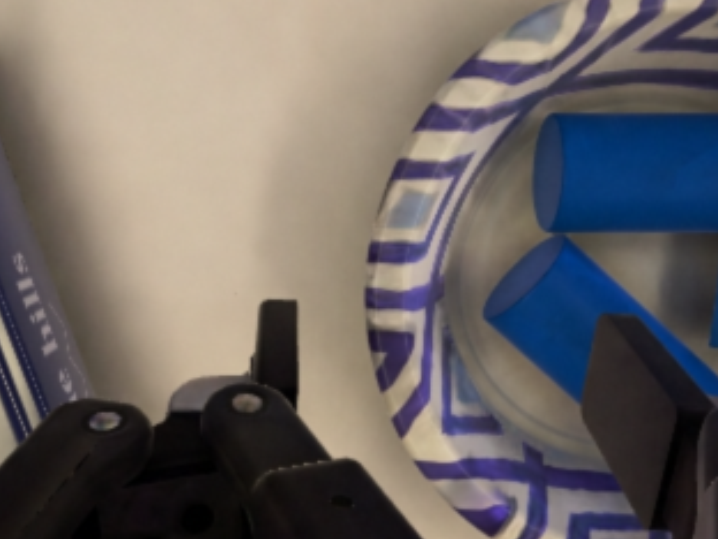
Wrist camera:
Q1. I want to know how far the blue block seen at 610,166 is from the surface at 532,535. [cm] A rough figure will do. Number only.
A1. 9

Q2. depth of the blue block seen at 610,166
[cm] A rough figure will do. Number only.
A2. 22

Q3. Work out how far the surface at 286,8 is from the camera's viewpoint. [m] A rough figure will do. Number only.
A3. 0.24

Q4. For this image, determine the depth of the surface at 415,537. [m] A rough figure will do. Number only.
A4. 0.09

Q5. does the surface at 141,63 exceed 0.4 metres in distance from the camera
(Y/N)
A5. N

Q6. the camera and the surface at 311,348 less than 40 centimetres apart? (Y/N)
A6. Y

